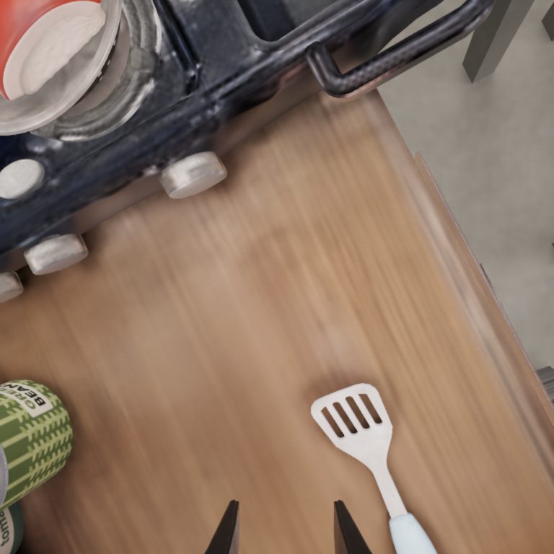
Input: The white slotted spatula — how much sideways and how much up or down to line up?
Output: right by 6.0 cm, down by 5.7 cm
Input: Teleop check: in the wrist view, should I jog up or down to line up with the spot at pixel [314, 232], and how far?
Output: up by 9.2 cm
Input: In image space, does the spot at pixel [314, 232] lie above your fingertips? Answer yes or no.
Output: yes
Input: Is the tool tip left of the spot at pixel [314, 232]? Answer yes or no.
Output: yes
